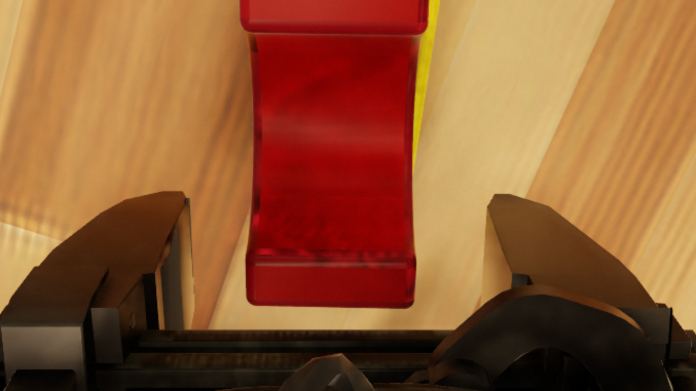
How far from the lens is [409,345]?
0.13 metres

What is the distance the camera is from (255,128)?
17.0 centimetres

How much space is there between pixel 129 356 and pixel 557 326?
0.06 meters

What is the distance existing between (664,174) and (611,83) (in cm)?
2.6

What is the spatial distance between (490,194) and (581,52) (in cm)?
3.8

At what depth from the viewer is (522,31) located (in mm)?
203

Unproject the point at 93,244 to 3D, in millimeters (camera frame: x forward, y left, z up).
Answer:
(136, 38, -7)

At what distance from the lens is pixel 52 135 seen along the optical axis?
211 mm

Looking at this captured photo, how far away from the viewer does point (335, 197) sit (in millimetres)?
168

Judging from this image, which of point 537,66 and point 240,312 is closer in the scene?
point 537,66

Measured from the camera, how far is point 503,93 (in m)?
0.21

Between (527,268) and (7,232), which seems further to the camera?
(7,232)

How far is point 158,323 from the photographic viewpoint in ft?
0.43

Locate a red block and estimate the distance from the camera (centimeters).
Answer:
(332, 142), 17.0 centimeters

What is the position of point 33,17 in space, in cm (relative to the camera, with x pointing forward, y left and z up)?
(20.1, 6.9, 3.9)

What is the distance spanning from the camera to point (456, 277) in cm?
22.4

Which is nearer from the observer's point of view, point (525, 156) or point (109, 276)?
point (109, 276)

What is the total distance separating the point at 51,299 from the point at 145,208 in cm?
3.6
